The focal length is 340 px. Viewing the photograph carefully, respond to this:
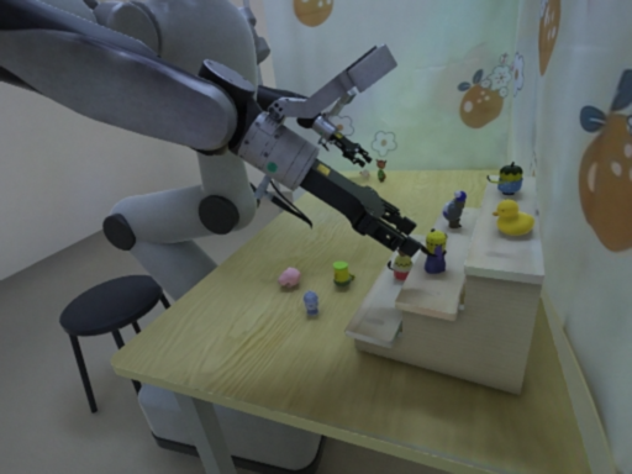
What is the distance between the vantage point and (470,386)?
0.401 metres

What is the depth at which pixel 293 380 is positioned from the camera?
0.438 meters

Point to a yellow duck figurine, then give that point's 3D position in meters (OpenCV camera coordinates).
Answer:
(507, 216), at (0.199, -0.021, 0.356)

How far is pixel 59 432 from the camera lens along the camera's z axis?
4.188 ft

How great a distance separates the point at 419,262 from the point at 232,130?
0.278 meters

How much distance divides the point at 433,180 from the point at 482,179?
0.455 feet

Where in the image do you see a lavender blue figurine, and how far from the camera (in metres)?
(309, 304), 0.540 metres

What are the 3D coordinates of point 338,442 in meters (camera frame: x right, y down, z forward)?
(0.074, 0.670, 1.121)

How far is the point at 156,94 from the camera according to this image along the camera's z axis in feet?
1.011

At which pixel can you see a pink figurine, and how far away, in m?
[293, 275], 0.618 m

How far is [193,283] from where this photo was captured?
1012 mm

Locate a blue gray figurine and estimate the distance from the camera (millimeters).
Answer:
(456, 204), 504 millimeters

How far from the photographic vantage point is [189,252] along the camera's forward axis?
1030mm

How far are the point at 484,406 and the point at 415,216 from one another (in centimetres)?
53.8

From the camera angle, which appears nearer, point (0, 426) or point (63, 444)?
point (63, 444)

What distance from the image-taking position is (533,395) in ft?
1.252

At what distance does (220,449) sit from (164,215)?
58.1 centimetres

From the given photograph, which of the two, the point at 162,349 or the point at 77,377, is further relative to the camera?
the point at 77,377

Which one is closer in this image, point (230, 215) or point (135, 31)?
point (135, 31)

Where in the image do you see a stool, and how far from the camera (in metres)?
(101, 315), 1.134 metres

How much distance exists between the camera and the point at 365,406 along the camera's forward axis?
39.3 centimetres

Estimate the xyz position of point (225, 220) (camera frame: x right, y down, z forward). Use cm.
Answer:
(-22.4, -4.1, 84.9)
